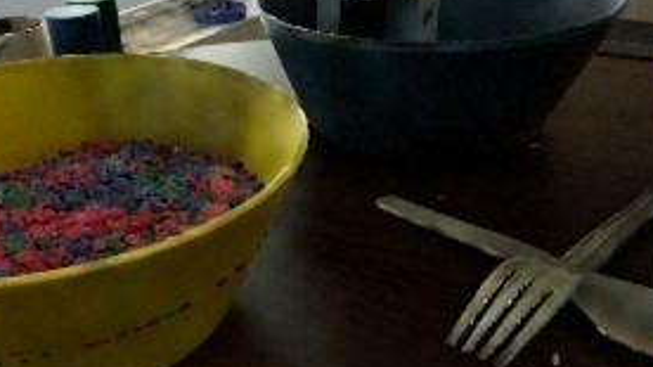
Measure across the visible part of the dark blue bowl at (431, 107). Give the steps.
True size ~ 13.8 cm
Edges: (277, 56), (593, 56)
Size in the image = 593 - 277 = 316 px
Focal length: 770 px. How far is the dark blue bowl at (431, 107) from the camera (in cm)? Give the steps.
Depth = focal length * true size / size in the image = 770 * 13.8 / 316 = 33.6 cm
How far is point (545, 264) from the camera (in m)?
0.27
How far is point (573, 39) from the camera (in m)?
0.32
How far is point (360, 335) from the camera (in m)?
0.26
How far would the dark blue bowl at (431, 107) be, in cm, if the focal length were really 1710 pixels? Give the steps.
Depth = focal length * true size / size in the image = 1710 * 13.8 / 316 = 74.7 cm
